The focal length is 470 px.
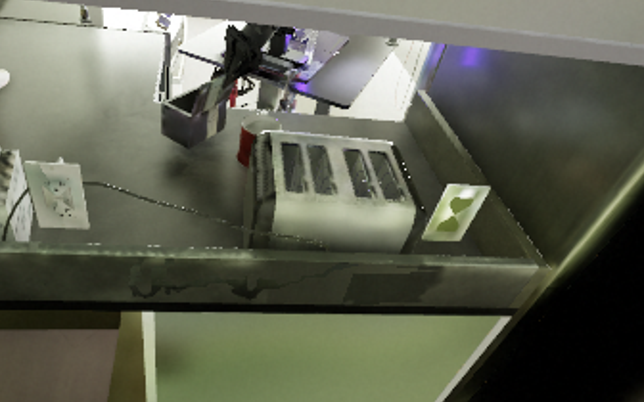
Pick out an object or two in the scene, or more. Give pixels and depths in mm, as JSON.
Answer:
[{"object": "small dark box", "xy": [188, 125], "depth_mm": 987}, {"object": "outlet", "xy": [50, 188], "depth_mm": 554}, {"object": "toaster", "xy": [376, 190], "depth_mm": 772}]

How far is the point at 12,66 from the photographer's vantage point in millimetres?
1175

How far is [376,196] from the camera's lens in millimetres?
760

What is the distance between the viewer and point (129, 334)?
4.808 ft

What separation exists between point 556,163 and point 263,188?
1.733ft

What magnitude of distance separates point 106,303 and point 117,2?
48.3 cm

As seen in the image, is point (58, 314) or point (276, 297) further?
point (58, 314)

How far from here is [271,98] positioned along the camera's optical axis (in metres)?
1.55

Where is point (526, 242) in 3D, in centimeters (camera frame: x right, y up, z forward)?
(35.9, -7.5, 90.1)

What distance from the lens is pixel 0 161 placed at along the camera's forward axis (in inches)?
27.26

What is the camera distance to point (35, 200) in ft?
1.84

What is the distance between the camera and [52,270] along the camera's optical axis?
648 millimetres

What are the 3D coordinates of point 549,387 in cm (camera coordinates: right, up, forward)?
(52.7, -44.5, 118.4)

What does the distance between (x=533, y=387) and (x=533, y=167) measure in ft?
1.84

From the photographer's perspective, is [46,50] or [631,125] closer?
[631,125]

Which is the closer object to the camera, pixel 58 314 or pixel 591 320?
pixel 591 320

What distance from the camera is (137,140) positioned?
41.03 inches

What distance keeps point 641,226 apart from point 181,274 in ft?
2.41
